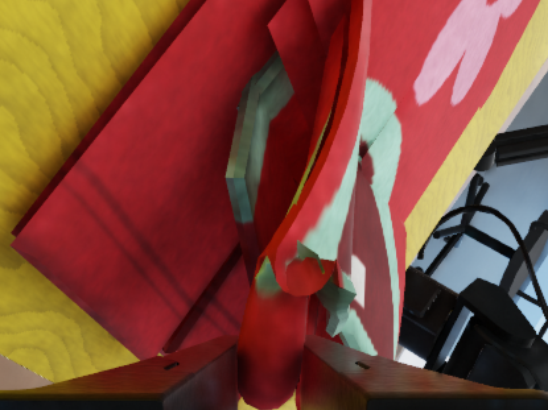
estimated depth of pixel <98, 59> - 17.0 centimetres
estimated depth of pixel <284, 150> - 23.6 centimetres
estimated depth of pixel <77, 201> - 17.1 centimetres
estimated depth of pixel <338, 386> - 14.1 centimetres
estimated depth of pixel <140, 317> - 21.8 centimetres
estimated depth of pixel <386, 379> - 13.4 centimetres
